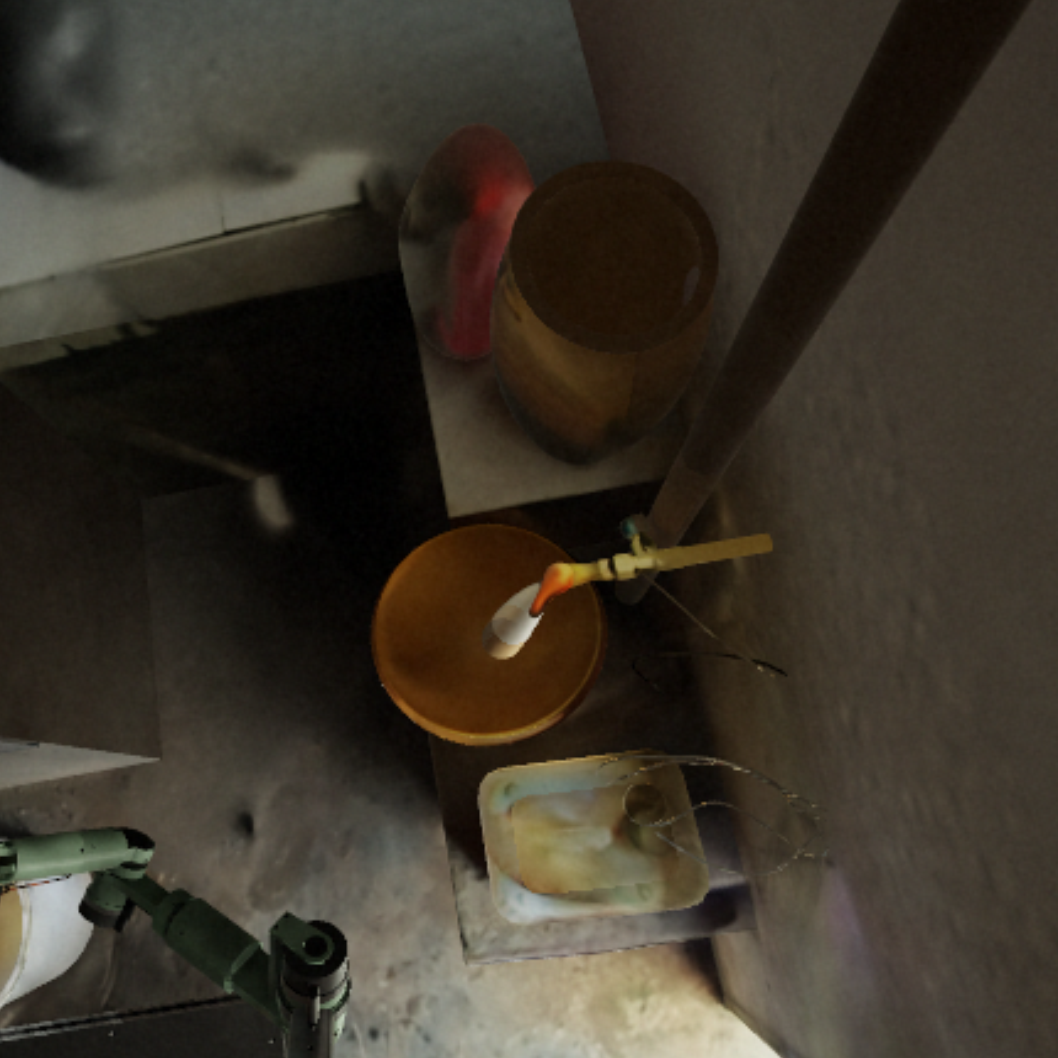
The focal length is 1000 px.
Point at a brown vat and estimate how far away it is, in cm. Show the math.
Pixel: (606, 289)
Endpoints: (570, 465), (630, 162)
Span in pixels = √((630 - 570)² + (465 - 162)²) = 309 px
Real span ≈ 37.7 cm
Distance from the camera = focal length × real span / span in pixels = 1000 × 37.7 / 309 = 122.0 cm
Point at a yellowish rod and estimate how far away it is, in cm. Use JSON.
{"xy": [658, 559], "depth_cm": 105.8}
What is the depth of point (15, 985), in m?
1.672
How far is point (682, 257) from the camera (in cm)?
117.0
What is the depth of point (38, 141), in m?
1.596
